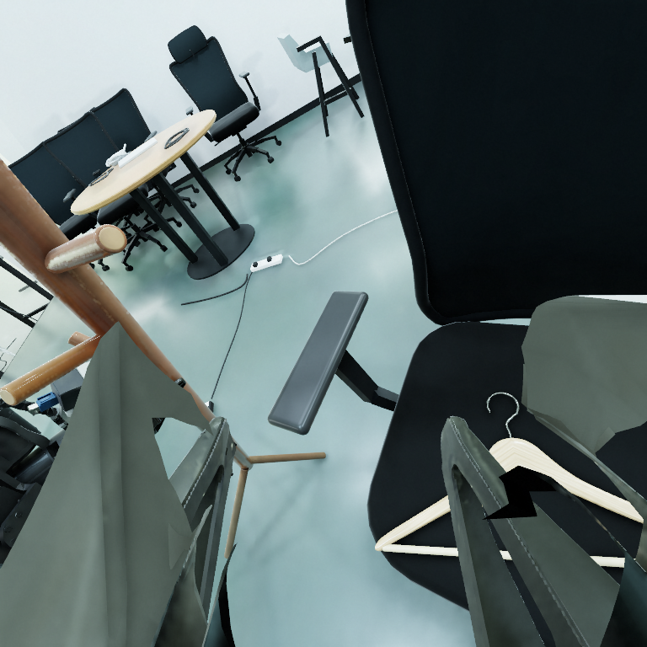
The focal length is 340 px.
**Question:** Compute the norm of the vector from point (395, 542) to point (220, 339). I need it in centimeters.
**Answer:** 148.4 cm

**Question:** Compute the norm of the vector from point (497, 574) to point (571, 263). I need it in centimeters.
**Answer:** 60.4 cm

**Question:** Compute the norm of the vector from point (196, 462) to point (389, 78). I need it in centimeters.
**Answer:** 57.0 cm

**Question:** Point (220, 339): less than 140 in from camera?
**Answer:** yes

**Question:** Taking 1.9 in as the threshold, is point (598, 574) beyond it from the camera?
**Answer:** yes

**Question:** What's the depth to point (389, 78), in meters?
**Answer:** 0.488 m

